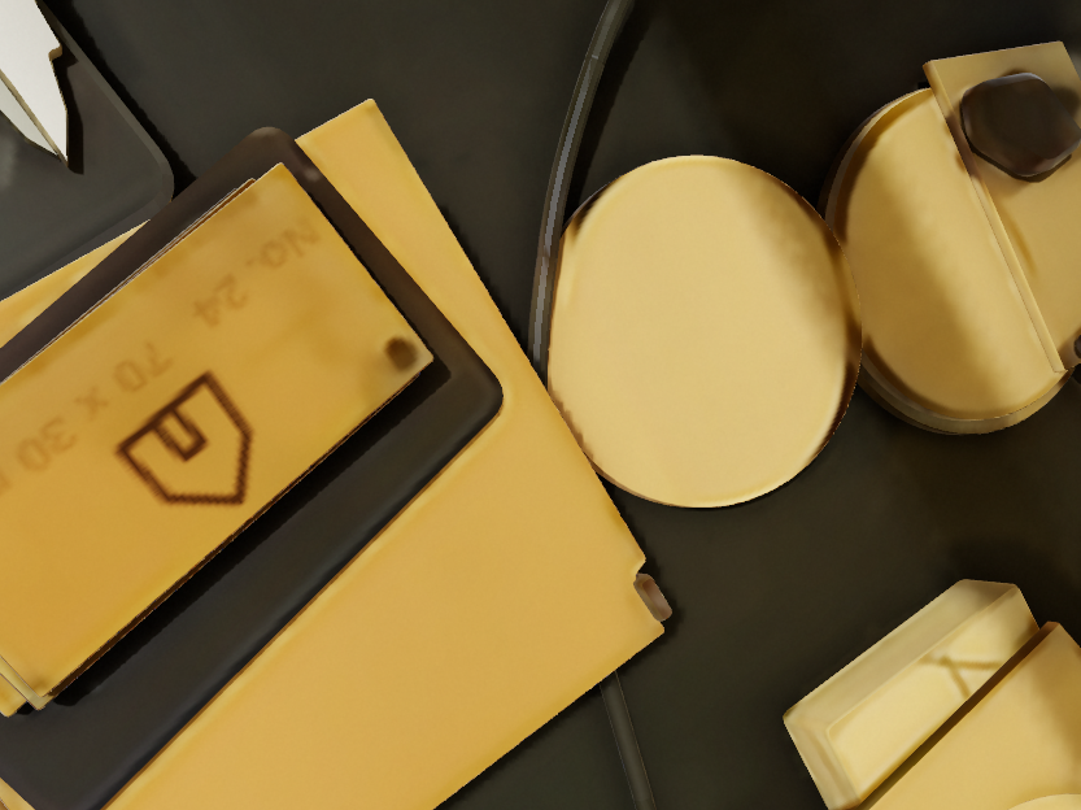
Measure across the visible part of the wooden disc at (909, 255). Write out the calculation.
Real span ≈ 6.8 cm
Edges: (854, 140), (989, 419)
Apparent span = √((989 - 854)² + (419 - 140)²) = 310 px
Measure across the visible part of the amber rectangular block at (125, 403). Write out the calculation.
Real span ≈ 3.3 cm
Edges: (68, 331), (230, 535)
Apparent span = √((230 - 68)² + (535 - 331)²) = 260 px
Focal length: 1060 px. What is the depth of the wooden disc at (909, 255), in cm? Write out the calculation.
Depth = focal length · real span / apparent span = 1060 · 6.8 / 310 = 23.3 cm
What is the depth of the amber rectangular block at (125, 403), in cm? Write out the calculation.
Depth = focal length · real span / apparent span = 1060 · 3.3 / 260 = 13.5 cm
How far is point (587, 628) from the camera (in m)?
0.167
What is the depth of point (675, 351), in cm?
21.1
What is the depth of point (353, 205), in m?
0.156
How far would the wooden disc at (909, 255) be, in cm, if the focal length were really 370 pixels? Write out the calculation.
Depth = focal length · real span / apparent span = 370 · 6.8 / 310 = 8.1 cm
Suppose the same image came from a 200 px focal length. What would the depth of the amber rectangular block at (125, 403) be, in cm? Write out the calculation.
Depth = focal length · real span / apparent span = 200 · 3.3 / 260 = 2.5 cm
